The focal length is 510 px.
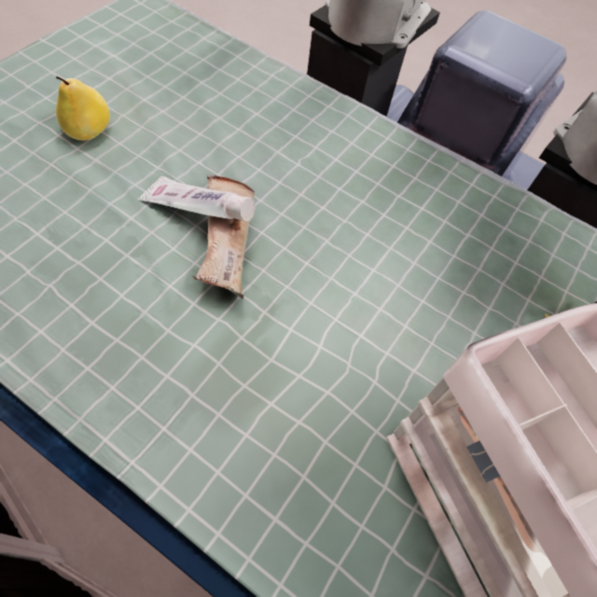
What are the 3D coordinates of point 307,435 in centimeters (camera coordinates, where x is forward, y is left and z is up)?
(57.6, -1.0, -15.5)

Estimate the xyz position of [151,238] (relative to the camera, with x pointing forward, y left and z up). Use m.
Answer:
(0.689, 0.200, 0.082)

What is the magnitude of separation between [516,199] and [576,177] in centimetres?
12.9

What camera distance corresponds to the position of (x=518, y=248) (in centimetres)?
74.4

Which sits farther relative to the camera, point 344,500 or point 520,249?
point 520,249

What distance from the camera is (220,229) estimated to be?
0.669 metres

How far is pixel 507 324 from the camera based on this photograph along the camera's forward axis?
67.4cm

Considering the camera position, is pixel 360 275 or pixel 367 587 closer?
pixel 367 587

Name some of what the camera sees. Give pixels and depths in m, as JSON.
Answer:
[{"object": "brown snack packet", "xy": [220, 233], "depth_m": 0.664}, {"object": "yellow pear", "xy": [87, 105], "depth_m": 0.733}, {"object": "white toothpaste tube", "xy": [199, 201], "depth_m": 0.671}]

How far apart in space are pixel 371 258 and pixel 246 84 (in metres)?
0.404

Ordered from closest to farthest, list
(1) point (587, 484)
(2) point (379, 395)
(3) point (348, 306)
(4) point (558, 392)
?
(1) point (587, 484) → (4) point (558, 392) → (2) point (379, 395) → (3) point (348, 306)

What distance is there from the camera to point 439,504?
1.789 feet

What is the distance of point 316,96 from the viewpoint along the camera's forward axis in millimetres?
874

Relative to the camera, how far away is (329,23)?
953 mm

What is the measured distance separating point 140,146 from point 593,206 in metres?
0.736

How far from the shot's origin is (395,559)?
1.704 feet

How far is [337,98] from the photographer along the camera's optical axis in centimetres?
87.6

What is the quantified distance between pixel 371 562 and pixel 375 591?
2.6 cm
